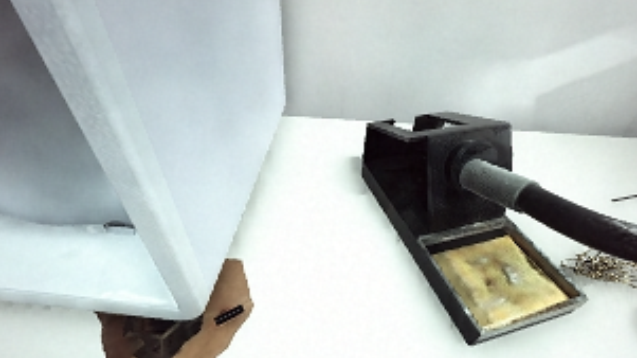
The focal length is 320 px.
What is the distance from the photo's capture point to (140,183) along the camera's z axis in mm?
108

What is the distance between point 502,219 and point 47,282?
11.08 inches

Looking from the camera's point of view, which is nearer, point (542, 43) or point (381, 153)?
point (381, 153)

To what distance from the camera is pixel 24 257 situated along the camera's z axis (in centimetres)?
18.7

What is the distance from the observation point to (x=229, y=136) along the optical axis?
184mm

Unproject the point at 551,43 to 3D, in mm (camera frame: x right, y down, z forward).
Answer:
(204, -116, 293)

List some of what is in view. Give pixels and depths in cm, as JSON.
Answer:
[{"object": "black soldering iron stand", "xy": [498, 257], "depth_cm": 19.9}]

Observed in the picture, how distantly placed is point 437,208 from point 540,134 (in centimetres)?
21.9

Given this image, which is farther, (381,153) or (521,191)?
(381,153)

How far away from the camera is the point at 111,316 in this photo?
0.585ft

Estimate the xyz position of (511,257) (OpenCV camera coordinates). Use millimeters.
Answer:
(121, 51, 199)

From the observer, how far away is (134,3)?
0.098 meters

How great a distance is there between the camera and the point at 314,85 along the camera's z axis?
0.340 meters

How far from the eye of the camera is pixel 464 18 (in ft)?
0.945

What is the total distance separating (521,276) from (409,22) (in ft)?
0.739

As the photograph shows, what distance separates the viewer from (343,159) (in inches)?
11.83

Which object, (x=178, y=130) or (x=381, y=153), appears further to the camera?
(x=381, y=153)

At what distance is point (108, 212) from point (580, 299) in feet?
0.921
